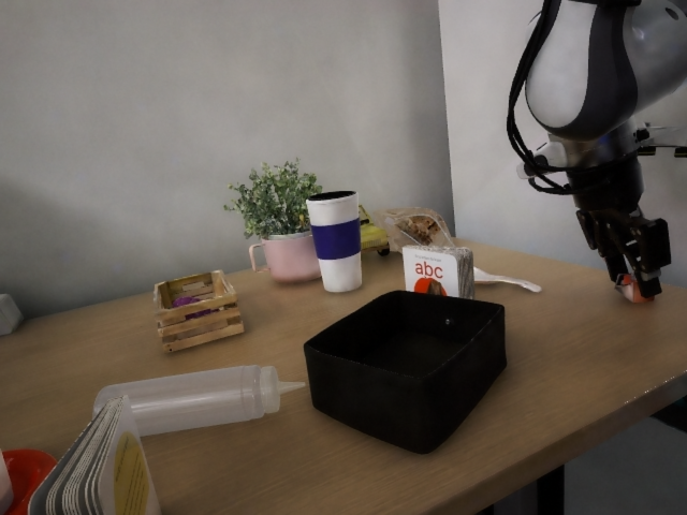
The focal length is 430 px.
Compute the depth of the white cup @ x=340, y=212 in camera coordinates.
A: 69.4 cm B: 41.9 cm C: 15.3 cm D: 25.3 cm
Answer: A: 69.4 cm
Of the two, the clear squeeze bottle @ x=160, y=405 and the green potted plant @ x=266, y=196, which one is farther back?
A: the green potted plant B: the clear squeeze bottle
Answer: A: the green potted plant
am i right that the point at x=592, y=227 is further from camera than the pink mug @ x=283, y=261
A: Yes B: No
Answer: B: No
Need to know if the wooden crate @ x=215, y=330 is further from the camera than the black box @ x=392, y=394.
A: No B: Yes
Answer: B: Yes
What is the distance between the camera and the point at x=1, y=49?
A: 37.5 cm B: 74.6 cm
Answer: B: 74.6 cm
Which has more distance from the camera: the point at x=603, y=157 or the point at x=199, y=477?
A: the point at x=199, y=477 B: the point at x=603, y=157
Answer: B: the point at x=603, y=157
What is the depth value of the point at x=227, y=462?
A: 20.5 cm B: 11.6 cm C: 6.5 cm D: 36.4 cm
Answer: D: 36.4 cm
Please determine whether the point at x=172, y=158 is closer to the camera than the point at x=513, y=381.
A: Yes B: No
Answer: B: No
